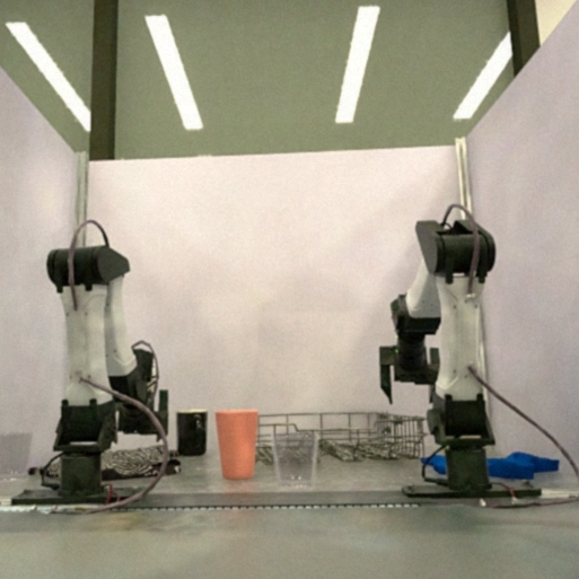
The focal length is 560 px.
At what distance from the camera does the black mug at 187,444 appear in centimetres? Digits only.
145.5
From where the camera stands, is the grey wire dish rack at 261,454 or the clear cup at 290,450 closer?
clear cup
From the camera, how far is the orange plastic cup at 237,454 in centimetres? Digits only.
108.7
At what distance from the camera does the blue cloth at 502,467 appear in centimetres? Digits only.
106.7
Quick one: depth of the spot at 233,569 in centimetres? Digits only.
53.8
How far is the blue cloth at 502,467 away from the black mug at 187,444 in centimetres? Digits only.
77.1
